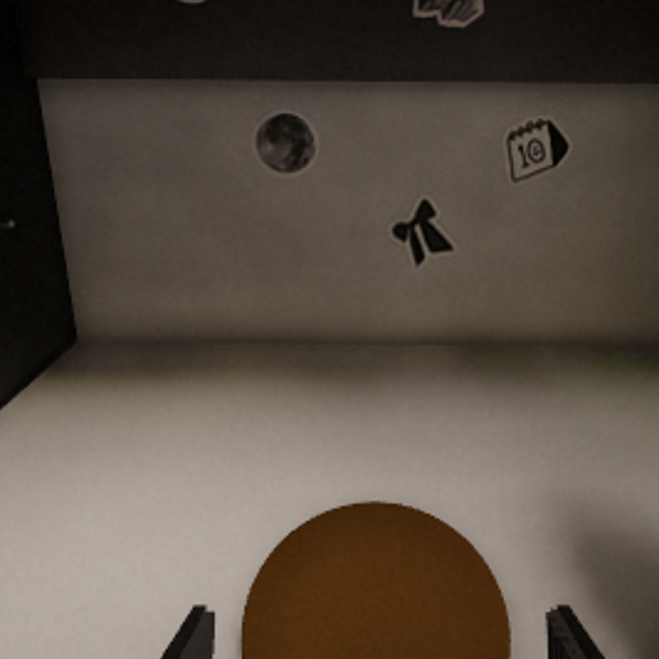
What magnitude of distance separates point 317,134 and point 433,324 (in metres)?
0.167

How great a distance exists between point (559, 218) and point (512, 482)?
0.603ft

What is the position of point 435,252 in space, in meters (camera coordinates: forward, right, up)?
(0.362, 0.081, 0.061)

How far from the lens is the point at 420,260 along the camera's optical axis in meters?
0.366

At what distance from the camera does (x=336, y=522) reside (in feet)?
0.815

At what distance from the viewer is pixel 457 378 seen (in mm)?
351

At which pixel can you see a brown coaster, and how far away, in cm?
(312, 650), 20.4 cm

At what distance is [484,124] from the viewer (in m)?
0.313

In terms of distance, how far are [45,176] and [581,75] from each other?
1.187 feet

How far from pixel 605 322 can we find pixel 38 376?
0.405m

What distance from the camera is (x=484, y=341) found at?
39.4 cm

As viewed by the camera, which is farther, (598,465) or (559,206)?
(559,206)

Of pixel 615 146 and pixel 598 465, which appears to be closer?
pixel 598 465

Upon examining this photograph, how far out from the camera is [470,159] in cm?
32.6

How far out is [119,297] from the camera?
0.398 m

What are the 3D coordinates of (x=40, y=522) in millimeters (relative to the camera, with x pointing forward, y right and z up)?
(268, -125, -77)

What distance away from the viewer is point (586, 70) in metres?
0.279

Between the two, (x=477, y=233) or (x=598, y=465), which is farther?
(x=477, y=233)
